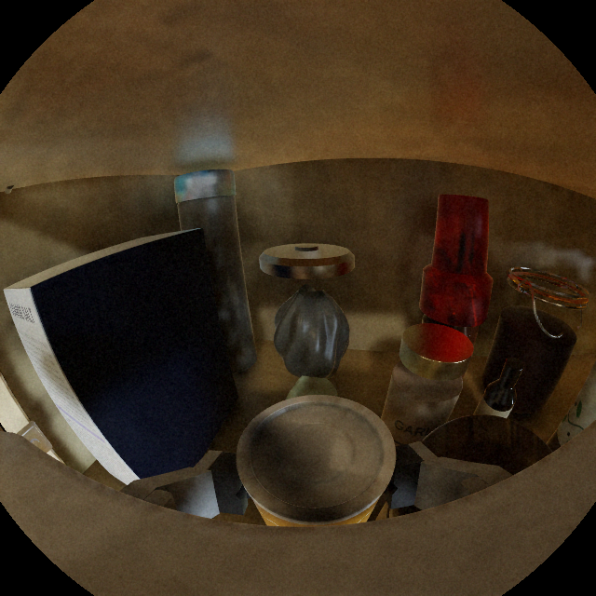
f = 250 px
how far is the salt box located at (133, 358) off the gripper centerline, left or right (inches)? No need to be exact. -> 4 in to the left.
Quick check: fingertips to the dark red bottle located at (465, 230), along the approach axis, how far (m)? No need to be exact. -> 0.06 m.
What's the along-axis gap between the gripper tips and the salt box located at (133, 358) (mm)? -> 25 mm.
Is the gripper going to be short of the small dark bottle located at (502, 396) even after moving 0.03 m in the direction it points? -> Yes.
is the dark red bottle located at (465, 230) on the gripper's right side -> Yes.
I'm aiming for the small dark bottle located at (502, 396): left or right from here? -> Right.
